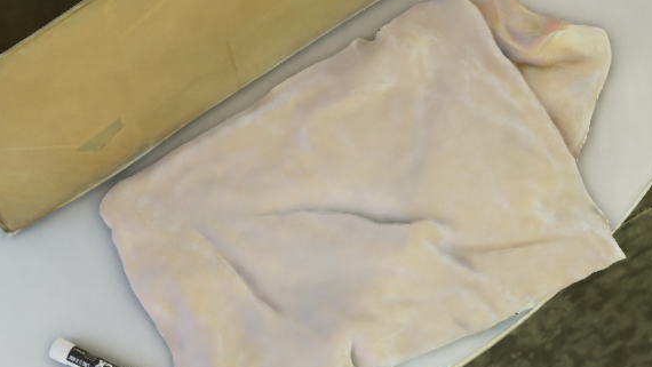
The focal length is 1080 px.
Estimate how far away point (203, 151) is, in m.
0.990
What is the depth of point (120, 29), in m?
0.817
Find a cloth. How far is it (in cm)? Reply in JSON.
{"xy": [347, 159], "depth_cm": 97.7}
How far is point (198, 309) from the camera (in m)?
0.941
